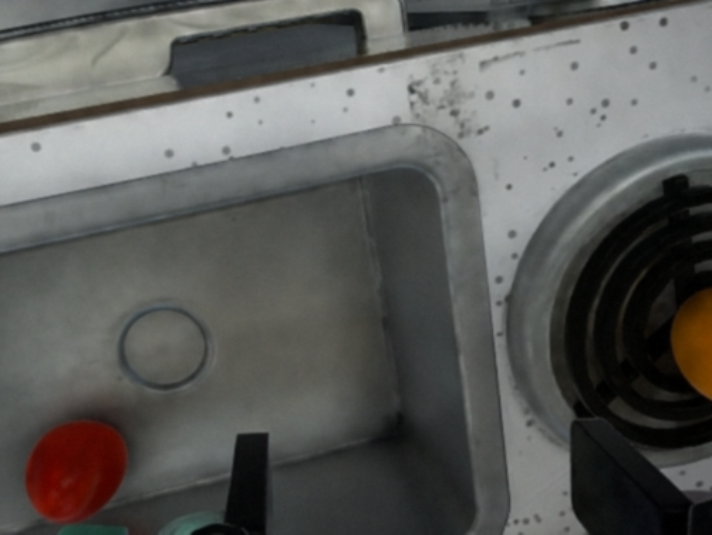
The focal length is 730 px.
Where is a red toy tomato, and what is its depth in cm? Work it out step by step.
Position in the image: (94, 463)
Opposite edges: (32, 450), (116, 491)
Apparent size = √((116 - 32)² + (491 - 450)²) = 93 px
Real size ≈ 4.1 cm
Depth = focal length × real size / apparent size = 730 × 4.1 / 93 = 32.2 cm
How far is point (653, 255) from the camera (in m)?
0.256
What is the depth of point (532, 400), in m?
0.274
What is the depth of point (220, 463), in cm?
34.3
